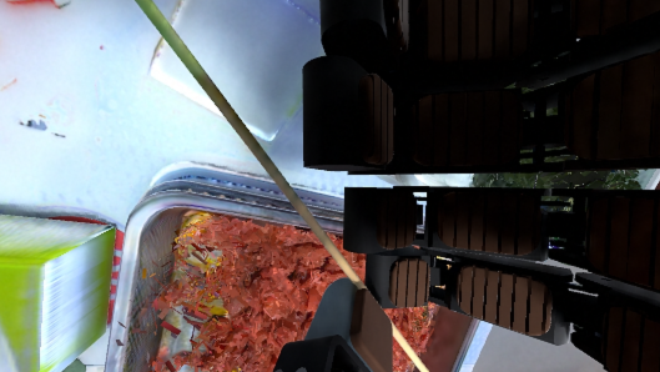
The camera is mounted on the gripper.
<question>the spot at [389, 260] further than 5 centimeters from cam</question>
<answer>yes</answer>
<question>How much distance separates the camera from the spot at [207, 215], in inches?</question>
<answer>7.7 inches</answer>
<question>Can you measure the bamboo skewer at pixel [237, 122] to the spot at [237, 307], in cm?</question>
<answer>20.7 centimeters</answer>
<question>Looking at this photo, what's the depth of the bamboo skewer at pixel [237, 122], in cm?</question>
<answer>5.4 centimeters</answer>
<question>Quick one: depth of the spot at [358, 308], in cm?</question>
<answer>6.8 centimeters</answer>
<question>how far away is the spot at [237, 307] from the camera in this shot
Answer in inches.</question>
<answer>8.1 inches</answer>
